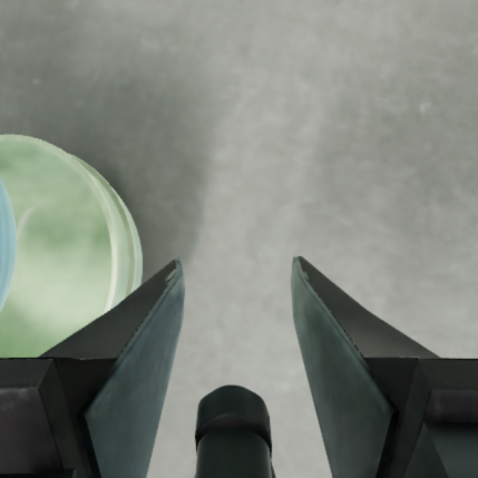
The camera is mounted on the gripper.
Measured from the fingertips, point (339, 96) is 7 inches away.
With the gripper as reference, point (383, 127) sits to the right.
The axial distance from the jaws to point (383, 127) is 6 inches.
